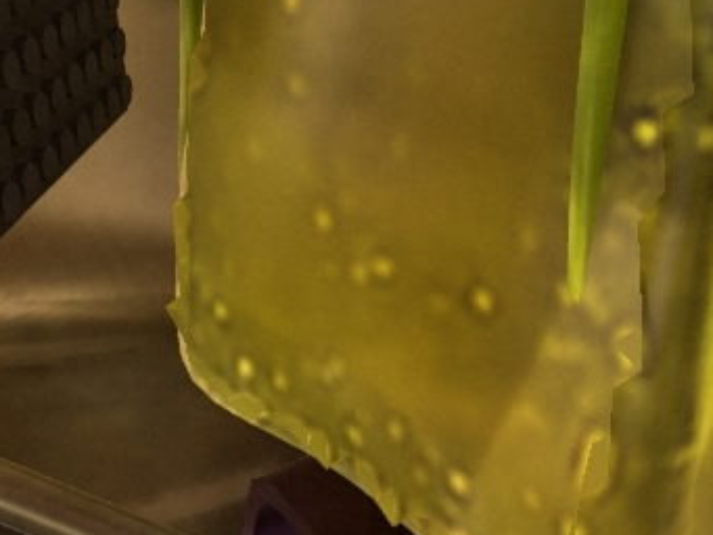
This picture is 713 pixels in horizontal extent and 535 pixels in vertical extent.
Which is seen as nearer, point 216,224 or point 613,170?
point 613,170

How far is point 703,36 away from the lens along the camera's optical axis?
107 millimetres

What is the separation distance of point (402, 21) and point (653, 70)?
31 millimetres

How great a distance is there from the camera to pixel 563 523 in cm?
12.6

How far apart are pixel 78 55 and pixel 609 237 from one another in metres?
0.053

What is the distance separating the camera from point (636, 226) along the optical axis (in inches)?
4.54

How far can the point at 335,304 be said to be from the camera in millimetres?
145

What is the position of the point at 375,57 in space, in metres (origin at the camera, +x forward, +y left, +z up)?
(0.134, -0.002, 0.023)

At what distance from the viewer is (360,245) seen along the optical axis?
140 millimetres

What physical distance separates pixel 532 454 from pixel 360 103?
0.140 ft

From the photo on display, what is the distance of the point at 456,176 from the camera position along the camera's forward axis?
0.426 ft

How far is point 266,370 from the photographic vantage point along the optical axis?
158 millimetres

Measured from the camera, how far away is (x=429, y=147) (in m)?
0.131

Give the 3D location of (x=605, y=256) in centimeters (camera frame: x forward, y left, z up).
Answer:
(11.9, -2.4, 0.1)

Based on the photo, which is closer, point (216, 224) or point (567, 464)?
point (567, 464)

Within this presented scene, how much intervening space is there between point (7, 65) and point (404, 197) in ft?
0.158

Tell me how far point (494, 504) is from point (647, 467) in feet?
0.066

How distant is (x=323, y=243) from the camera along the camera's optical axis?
14.4 cm

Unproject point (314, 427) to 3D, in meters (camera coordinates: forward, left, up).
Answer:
(0.155, 0.005, -0.020)

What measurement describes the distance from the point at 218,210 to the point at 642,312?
6.1cm
